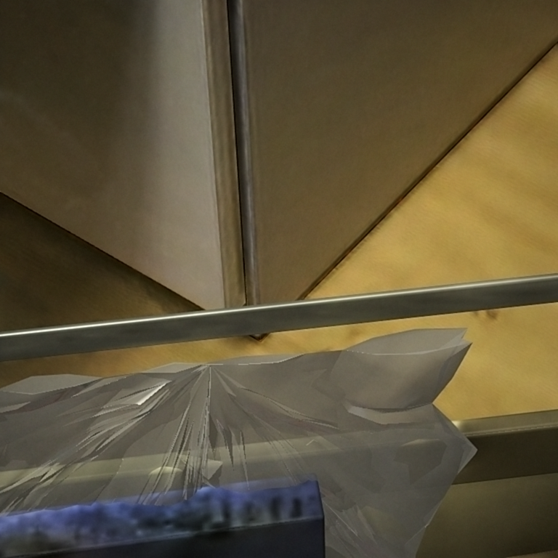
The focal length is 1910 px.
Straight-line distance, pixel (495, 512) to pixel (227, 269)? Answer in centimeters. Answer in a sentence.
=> As the crow flies, pixel (495, 512) to pixel (227, 269) is 35.2 centimetres.
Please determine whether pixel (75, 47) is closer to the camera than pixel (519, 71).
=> yep
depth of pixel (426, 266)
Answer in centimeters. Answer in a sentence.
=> In this image, the depth of pixel (426, 266) is roughly 113.5 centimetres.
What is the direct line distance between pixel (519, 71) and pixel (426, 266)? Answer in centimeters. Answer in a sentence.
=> The segment joining pixel (519, 71) and pixel (426, 266) has a length of 17.5 centimetres.
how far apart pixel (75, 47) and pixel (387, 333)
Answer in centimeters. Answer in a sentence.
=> Taking depth into account, pixel (75, 47) and pixel (387, 333) are 25.8 centimetres apart.
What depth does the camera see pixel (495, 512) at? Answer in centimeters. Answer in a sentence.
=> Seen from the camera, pixel (495, 512) lies at a depth of 70.0 centimetres.
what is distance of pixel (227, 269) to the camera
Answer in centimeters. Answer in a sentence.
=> The z-distance from the camera to pixel (227, 269) is 102.3 centimetres.
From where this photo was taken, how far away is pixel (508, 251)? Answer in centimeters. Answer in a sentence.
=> Pixel (508, 251) has a depth from the camera of 114.2 centimetres.
